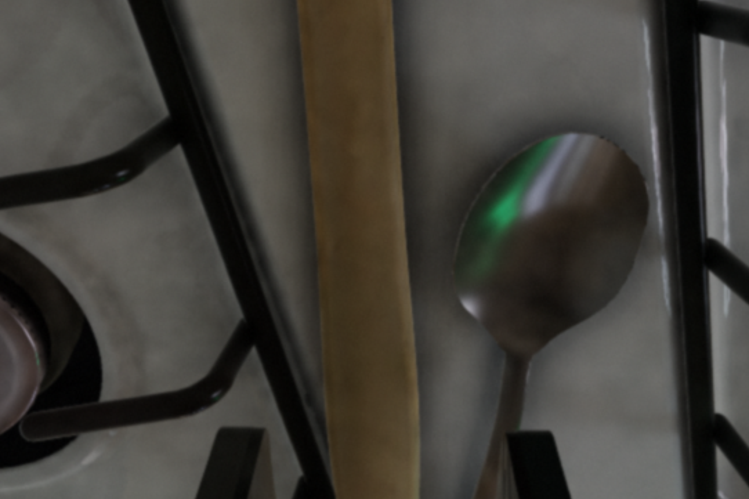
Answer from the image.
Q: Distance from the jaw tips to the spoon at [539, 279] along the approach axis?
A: 7.2 cm
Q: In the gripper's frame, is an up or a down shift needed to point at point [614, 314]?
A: Down
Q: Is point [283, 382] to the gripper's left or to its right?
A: Left
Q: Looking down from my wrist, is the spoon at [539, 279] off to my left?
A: No
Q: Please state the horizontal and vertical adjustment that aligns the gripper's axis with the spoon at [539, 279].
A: 3.7 cm right, 1.1 cm down
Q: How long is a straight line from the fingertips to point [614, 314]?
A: 9.5 cm
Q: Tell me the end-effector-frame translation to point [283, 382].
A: 2.9 cm left, 4.5 cm down, 7.3 cm forward
